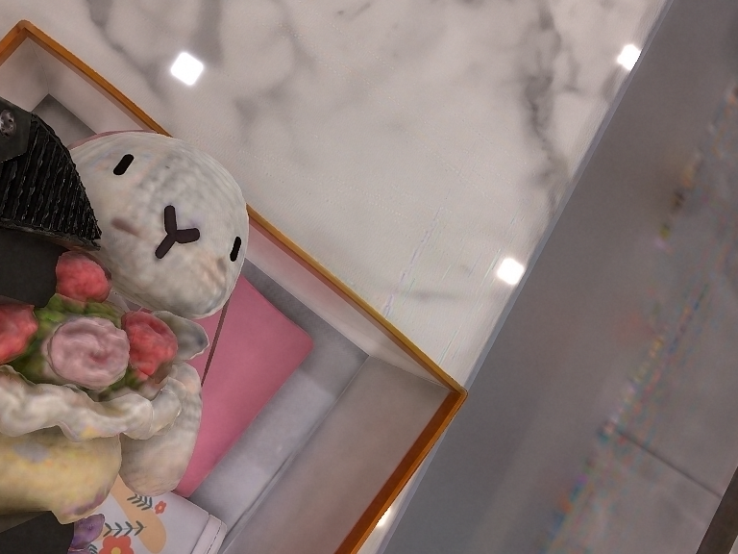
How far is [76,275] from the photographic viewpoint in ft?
0.566

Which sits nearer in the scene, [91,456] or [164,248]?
[91,456]

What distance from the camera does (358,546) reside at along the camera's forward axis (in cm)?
28.3

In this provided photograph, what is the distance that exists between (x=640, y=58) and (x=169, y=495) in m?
0.374

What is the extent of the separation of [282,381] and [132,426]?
8.17 inches

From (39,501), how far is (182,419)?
43 mm

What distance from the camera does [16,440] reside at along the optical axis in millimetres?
158

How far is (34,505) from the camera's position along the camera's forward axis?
0.534ft

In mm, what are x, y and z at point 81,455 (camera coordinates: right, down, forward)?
(-66, 41, 167)

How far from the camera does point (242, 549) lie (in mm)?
362

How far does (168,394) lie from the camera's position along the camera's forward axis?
7.08 inches

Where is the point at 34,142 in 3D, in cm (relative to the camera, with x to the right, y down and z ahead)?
(-6.8, -2.7, 14.9)

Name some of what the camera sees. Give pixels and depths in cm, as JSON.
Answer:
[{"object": "plush toy", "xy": [173, 252], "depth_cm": 19.3}]

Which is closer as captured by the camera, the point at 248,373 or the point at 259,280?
the point at 248,373

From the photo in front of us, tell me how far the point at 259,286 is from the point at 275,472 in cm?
9.9

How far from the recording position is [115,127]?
0.297 metres

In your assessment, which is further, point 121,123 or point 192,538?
point 192,538

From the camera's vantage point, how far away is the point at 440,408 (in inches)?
11.88
